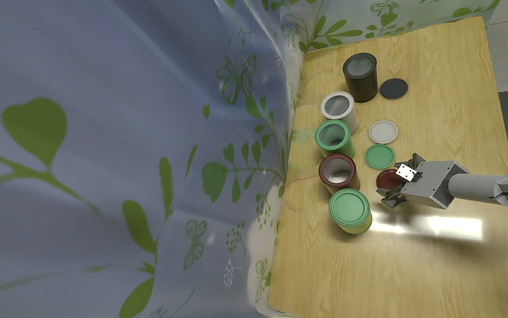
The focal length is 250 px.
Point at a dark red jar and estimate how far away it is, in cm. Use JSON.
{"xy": [340, 176], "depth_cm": 83.4}
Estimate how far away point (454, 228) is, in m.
0.654
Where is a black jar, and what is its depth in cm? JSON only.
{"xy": [365, 66], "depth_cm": 86.7}
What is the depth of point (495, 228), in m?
0.619
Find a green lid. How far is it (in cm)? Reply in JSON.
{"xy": [352, 214], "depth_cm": 64.6}
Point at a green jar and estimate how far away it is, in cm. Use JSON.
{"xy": [364, 224], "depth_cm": 65.9}
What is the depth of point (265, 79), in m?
0.694
